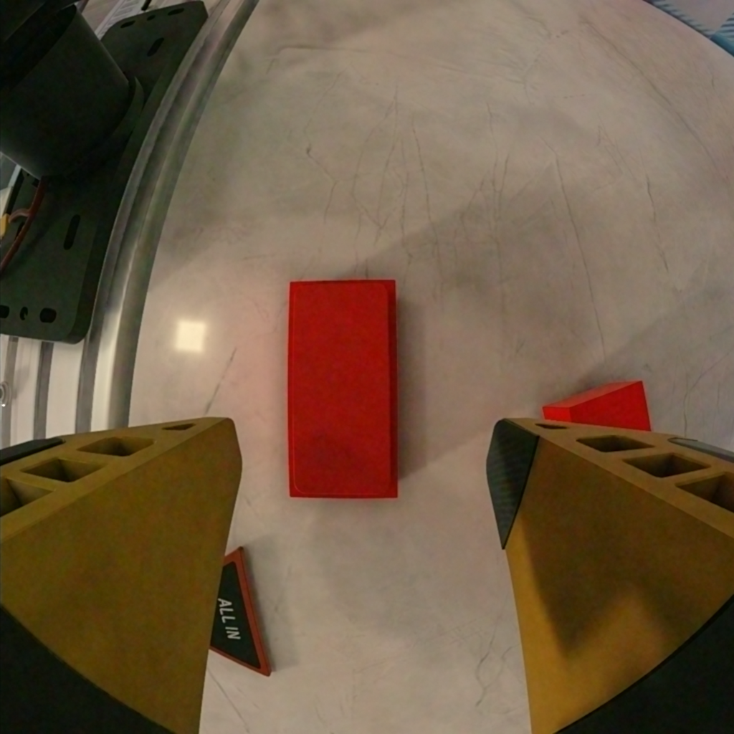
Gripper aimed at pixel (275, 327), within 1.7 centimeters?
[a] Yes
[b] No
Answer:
b
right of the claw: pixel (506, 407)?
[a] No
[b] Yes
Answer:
b
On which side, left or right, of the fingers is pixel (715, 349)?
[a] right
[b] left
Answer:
a
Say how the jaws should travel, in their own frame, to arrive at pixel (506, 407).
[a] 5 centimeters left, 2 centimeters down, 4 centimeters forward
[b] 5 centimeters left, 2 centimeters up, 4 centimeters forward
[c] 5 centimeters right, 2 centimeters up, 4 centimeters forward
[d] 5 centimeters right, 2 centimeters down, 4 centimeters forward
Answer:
d
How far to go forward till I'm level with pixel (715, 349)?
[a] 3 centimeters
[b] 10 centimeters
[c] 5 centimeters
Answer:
c
